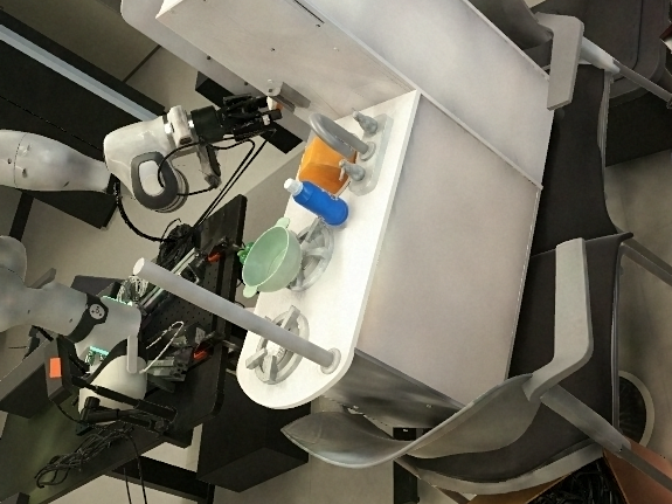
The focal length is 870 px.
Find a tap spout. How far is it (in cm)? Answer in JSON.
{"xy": [325, 126], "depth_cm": 141.5}
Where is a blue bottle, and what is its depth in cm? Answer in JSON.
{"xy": [332, 213], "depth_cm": 149.1}
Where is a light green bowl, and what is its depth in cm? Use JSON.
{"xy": [284, 262], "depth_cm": 145.8}
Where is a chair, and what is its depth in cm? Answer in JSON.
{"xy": [567, 429], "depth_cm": 150.6}
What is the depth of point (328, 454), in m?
1.461
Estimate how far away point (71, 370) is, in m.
2.378
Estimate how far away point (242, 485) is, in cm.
290.6
